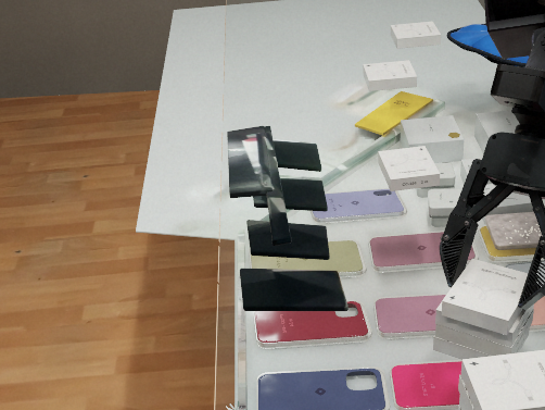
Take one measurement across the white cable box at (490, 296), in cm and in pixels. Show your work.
Real size ≈ 6.7 cm
Endpoints: (453, 285), (517, 304)
Apparent size = √((517 - 453)² + (304 - 285)²) = 67 px
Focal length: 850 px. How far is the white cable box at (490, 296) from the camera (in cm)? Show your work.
Depth = focal length × real size / apparent size = 850 × 6.7 / 67 = 85.0 cm
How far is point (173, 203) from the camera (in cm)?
148.6
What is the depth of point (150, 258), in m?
2.756
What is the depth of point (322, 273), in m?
0.980
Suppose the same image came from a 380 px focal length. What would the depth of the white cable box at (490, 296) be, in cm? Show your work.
Depth = focal length × real size / apparent size = 380 × 6.7 / 67 = 38.0 cm
